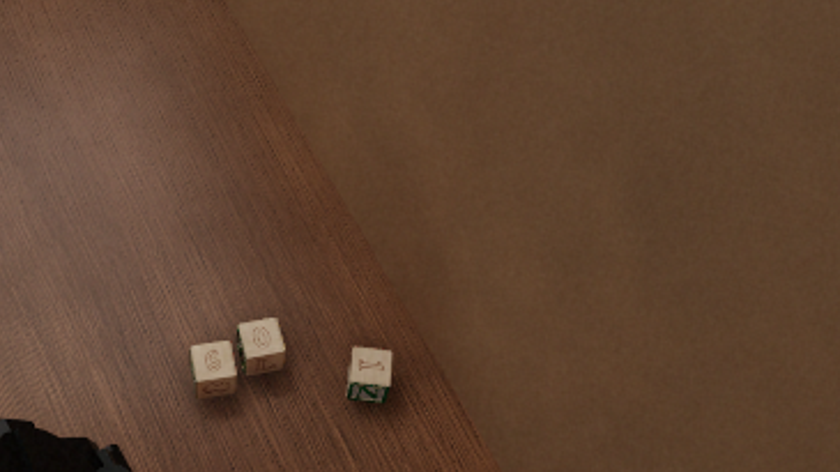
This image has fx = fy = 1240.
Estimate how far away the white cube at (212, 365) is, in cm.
91.2
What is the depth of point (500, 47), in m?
0.691
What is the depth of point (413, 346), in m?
0.951
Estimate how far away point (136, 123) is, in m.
1.038
